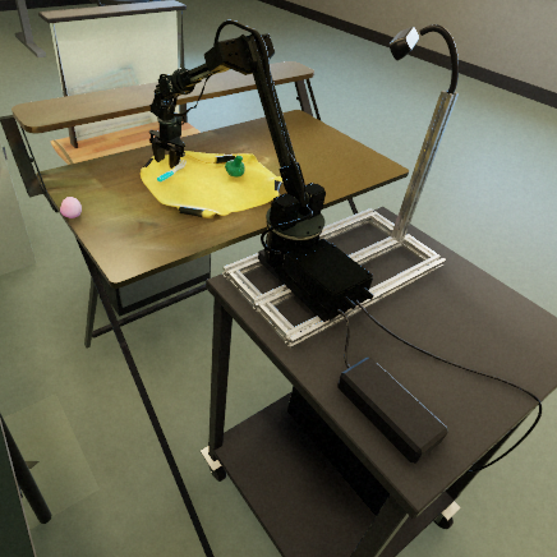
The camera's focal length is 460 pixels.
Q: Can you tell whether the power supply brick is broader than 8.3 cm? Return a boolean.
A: false
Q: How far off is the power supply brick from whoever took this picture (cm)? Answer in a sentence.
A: The picture puts the power supply brick at a depth of 61.0 cm.
